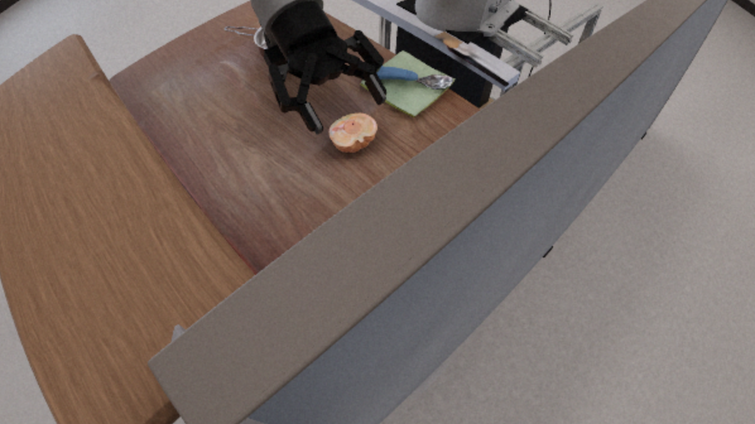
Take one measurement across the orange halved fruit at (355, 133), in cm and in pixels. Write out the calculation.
Real size ≈ 4.9 cm
Edges: (346, 115), (362, 148)
Size in pixels = √((362 − 346)² + (148 − 115)²) = 37 px
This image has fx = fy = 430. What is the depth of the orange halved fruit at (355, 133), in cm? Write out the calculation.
Depth = focal length × real size / size in pixels = 430 × 4.9 / 37 = 56.9 cm
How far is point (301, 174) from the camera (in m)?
0.525
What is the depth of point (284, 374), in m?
0.191
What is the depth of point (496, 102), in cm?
30.5
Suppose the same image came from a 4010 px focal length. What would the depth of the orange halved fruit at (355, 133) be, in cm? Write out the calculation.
Depth = focal length × real size / size in pixels = 4010 × 4.9 / 37 = 531.1 cm
